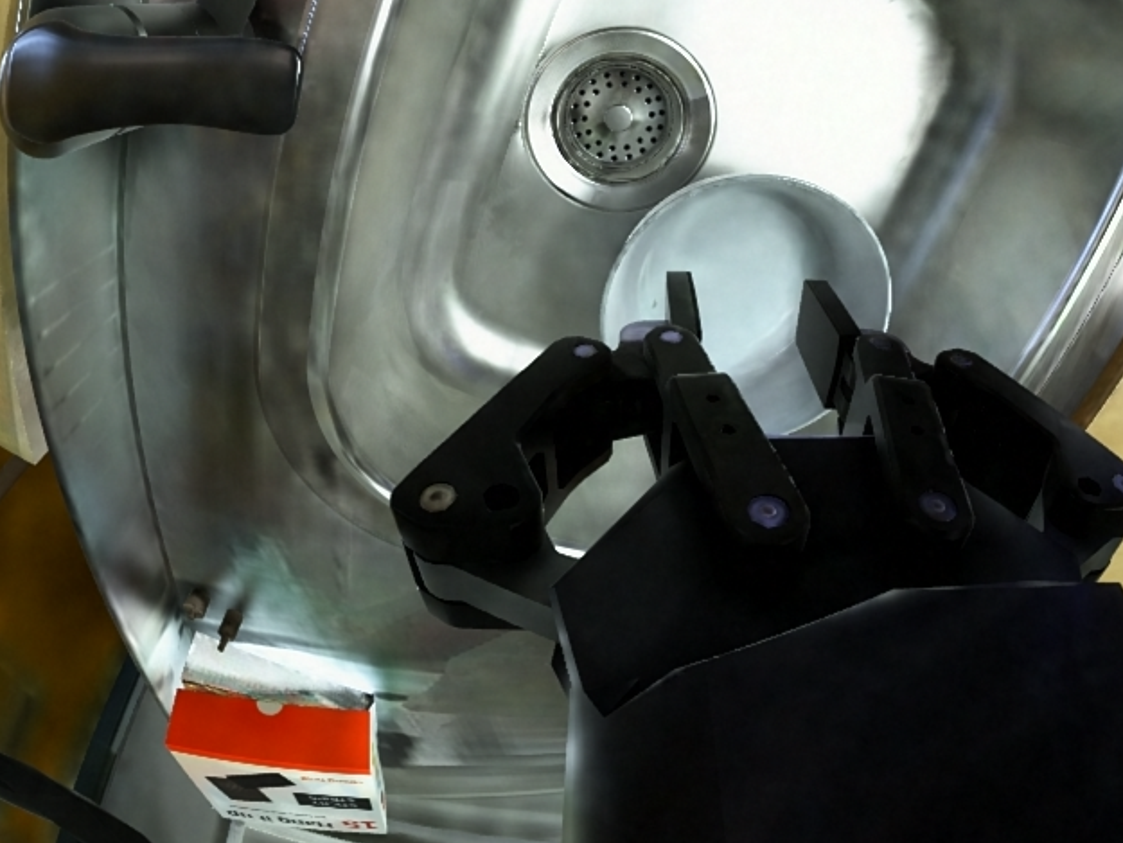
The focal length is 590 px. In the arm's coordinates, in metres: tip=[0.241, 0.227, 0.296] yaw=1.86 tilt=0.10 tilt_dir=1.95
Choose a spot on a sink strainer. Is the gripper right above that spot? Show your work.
Sink strainer: pixel (642, 121)
Where the gripper would land: (654, 160)
Error right in the picture: about -0.007 m
Error up in the picture: about 0.025 m
Picture right, in the arm's axes = (cos(yaw), sin(yaw)) = (cos(1.86), sin(1.86)) = (-0.285, 0.958)
Picture up, in the arm's axes = (-sin(yaw), cos(yaw)) = (-0.958, -0.285)
Move = error right * picture right + error up * picture up = -0.007 * (-0.285, 0.958) + 0.025 * (-0.958, -0.285) = (-0.022, -0.014) m
New position = tip + move = (0.241, 0.227) + (-0.022, -0.014) = (0.219, 0.213) m
Distance to move = sqrt((-0.022)^2 + (-0.014)^2) = 0.026 m
Lined up (within 0.02 m)? 0.026 >= 0.02, so no
